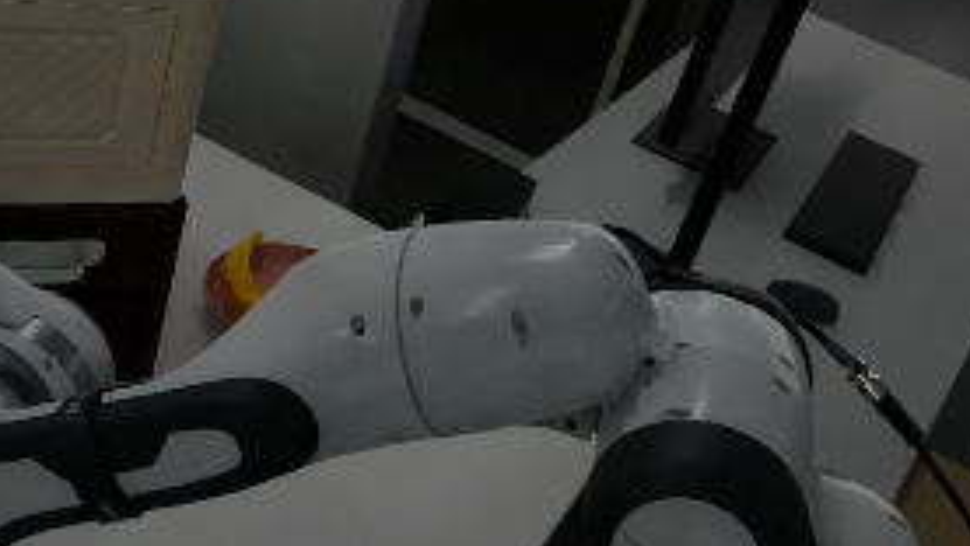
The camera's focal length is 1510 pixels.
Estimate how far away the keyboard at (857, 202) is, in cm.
227.4
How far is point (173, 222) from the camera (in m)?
1.390
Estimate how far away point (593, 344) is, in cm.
72.4
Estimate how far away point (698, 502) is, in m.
0.682
